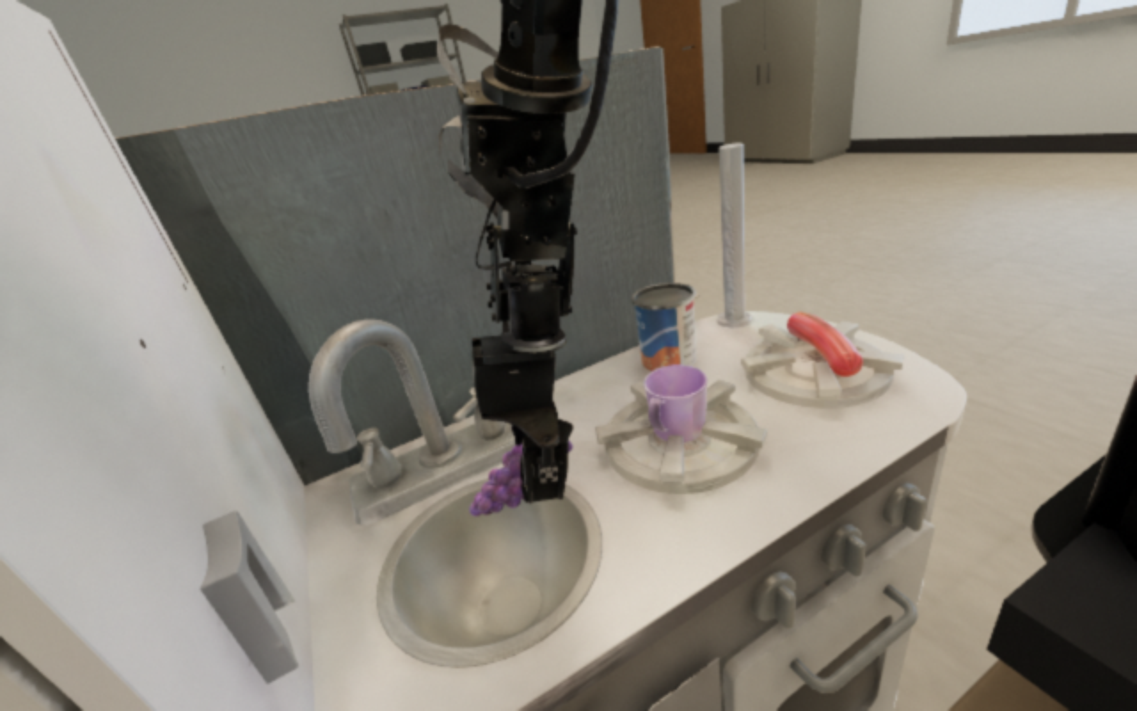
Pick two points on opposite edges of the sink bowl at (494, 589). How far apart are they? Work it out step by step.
Actual size ≈ 15.9 cm
Opposite edges: (381, 624), (596, 517)
Size in pixels = √((596 − 381)² + (624 − 517)²) = 240 px
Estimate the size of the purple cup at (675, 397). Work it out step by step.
Actual size ≈ 6.2 cm
Opposite edges: (675, 364), (675, 435)
Size in pixels = 435 − 364 = 71 px
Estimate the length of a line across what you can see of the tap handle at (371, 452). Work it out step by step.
Actual size ≈ 5.2 cm
Opposite edges: (359, 433), (391, 484)
Size in pixels = √((391 − 359)² + (484 − 433)²) = 60 px
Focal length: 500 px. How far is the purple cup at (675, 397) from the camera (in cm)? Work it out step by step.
Depth = focal length × actual size ÷ size in pixels = 500 × 6.2 ÷ 71 = 43.7 cm
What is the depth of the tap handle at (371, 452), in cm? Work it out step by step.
Depth = focal length × actual size ÷ size in pixels = 500 × 5.2 ÷ 60 = 43.3 cm
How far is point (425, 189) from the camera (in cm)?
46.9
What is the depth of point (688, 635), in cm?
32.4
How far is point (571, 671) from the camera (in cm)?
27.4
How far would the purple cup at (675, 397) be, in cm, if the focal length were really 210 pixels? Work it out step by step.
Depth = focal length × actual size ÷ size in pixels = 210 × 6.2 ÷ 71 = 18.3 cm
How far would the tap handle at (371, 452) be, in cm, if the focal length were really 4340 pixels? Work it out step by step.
Depth = focal length × actual size ÷ size in pixels = 4340 × 5.2 ÷ 60 = 376.1 cm
